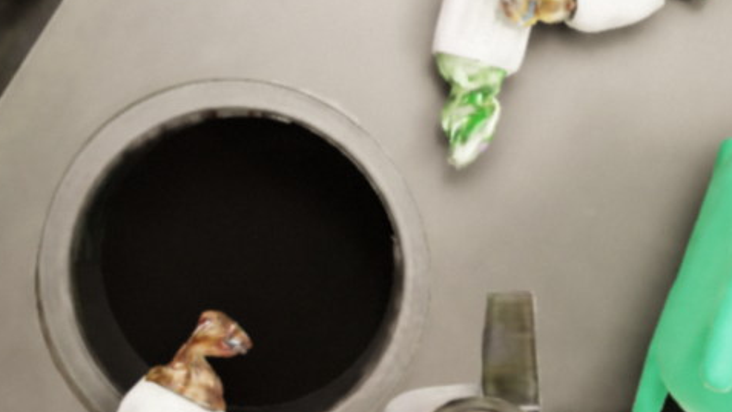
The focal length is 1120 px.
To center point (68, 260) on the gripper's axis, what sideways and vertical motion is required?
left: 12.4 centimeters; down: 1.4 centimeters
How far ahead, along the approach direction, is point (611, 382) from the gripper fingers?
around 7.7 centimeters
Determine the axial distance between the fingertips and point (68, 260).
around 6.9 centimeters
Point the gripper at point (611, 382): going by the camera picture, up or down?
down
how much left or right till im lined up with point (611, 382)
left: 0.4 centimeters
